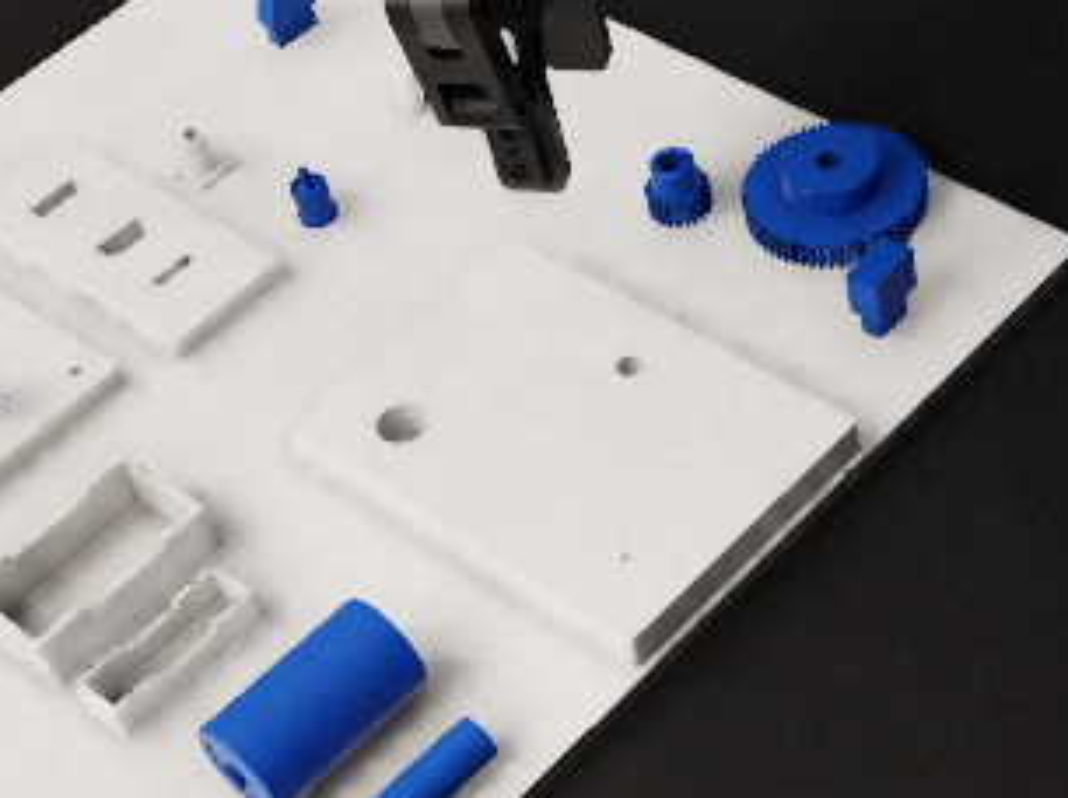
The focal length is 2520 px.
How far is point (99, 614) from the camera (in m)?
0.75
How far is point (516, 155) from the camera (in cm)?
75.3
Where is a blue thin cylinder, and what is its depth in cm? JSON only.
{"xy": [439, 782], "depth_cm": 69.9}
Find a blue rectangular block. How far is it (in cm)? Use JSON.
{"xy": [870, 292], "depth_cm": 78.9}
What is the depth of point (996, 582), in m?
0.75
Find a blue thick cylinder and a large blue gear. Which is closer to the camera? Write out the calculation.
Blue thick cylinder: at (376, 666), depth ≈ 70.8 cm
Large blue gear: at (845, 166), depth ≈ 83.2 cm
Depths: 70.8 < 83.2
Closer to the camera: blue thick cylinder
